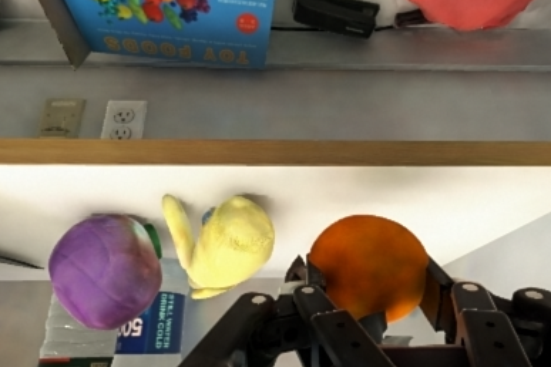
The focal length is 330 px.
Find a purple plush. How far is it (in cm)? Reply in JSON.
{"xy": [111, 295], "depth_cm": 22.8}
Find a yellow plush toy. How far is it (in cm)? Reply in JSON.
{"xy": [239, 233], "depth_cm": 20.7}
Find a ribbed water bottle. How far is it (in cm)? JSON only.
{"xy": [81, 349], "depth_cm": 31.3}
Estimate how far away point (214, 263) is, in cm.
22.7
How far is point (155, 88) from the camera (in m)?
0.626
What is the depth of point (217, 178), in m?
0.207
